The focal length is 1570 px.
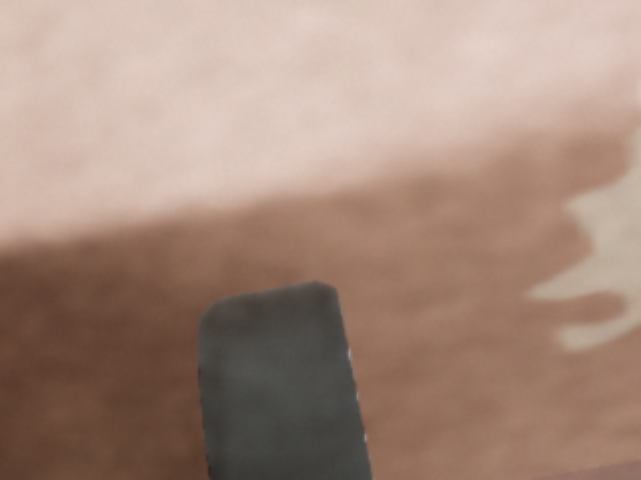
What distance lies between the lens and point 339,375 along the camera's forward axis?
17.59 inches

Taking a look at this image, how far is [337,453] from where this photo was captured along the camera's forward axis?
0.429 m

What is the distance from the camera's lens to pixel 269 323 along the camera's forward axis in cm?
47.0

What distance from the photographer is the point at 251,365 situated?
45.3 centimetres
